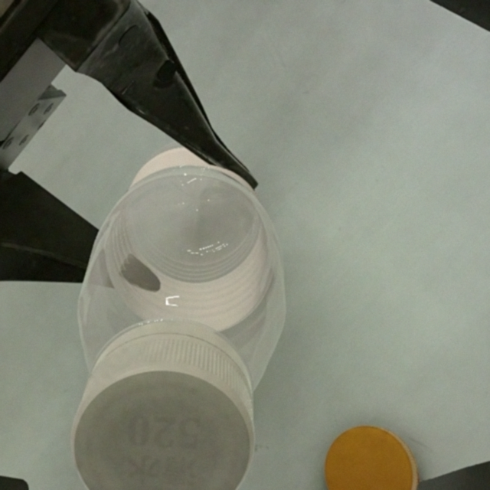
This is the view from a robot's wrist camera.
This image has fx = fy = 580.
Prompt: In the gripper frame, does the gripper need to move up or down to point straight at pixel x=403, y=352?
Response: Down.

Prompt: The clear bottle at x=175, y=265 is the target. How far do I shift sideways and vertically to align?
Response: 1.1cm left and 2.5cm up.

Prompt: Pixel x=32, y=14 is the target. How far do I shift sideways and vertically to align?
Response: 4.4cm left and 7.9cm up.

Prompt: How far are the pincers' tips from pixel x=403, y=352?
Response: 20.0cm.

